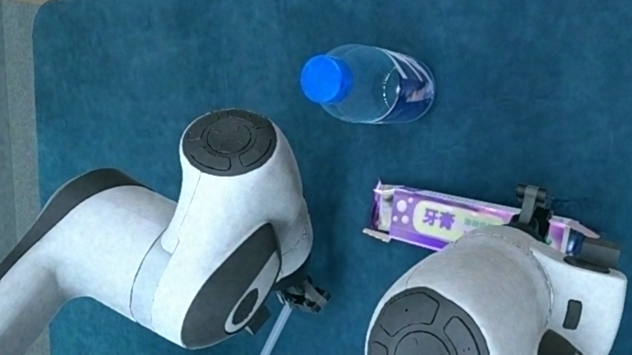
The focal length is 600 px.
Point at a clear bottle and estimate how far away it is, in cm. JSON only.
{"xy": [397, 80], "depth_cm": 54.1}
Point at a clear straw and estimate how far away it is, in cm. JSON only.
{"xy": [284, 311], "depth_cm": 75.1}
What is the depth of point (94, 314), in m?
0.935
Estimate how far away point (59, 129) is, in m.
0.916
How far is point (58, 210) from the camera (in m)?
0.451
